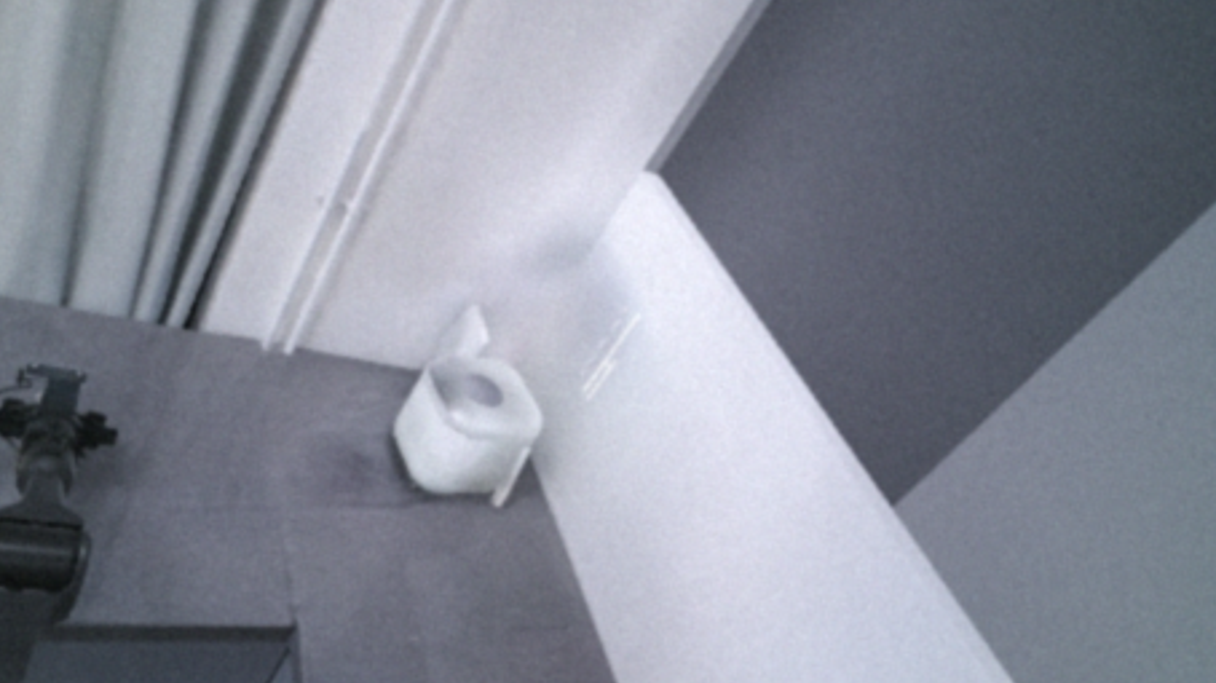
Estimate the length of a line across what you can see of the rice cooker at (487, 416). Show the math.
True size ~ 23.2 cm
Endpoints: (418, 382), (532, 439)
Size in the image = sqrt((532 - 418)**2 + (439 - 382)**2) = 127 px
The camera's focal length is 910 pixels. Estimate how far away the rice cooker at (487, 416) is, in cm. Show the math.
Distance from the camera = focal length * true size / size in the image = 910 * 23.2 / 127 = 166.2 cm
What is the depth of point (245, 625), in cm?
129.9
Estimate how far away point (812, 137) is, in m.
2.12
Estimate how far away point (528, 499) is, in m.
1.80
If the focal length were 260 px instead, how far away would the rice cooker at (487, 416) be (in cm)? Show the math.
Distance from the camera = focal length * true size / size in the image = 260 * 23.2 / 127 = 47.5 cm
